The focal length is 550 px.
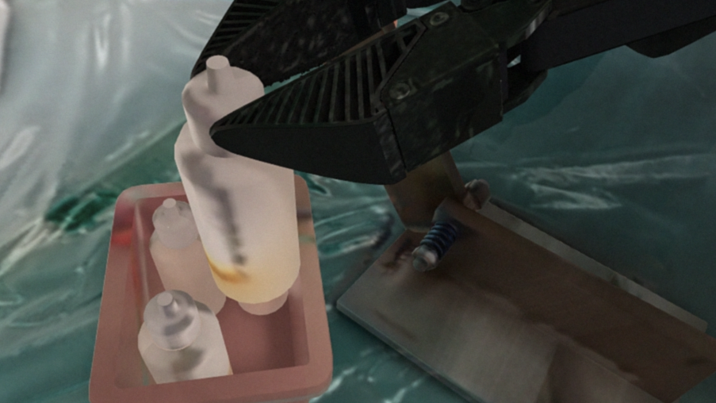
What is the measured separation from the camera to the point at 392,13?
18.8 centimetres

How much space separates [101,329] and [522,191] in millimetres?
327

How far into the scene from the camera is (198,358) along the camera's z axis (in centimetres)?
25.8

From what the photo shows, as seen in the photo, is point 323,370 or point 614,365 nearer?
point 323,370

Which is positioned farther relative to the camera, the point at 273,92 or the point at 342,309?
the point at 342,309

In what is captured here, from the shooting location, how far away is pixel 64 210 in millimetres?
411

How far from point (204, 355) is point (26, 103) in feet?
1.163

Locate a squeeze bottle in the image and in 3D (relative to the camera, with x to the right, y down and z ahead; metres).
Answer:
(227,220), at (-0.043, 0.006, 0.180)

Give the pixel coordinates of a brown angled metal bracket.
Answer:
(588,338)

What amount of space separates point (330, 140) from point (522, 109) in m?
0.418

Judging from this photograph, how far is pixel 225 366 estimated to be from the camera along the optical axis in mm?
291

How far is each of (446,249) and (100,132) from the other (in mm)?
316

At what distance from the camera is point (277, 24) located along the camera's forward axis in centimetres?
17.1

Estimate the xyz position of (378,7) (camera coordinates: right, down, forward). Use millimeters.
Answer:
(7, -64, 184)

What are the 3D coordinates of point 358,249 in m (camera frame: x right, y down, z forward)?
(0.001, 0.035, 0.404)

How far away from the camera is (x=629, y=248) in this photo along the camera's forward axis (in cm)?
42.0

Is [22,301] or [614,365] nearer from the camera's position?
[614,365]

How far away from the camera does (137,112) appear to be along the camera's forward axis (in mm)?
487

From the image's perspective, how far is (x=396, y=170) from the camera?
0.152m
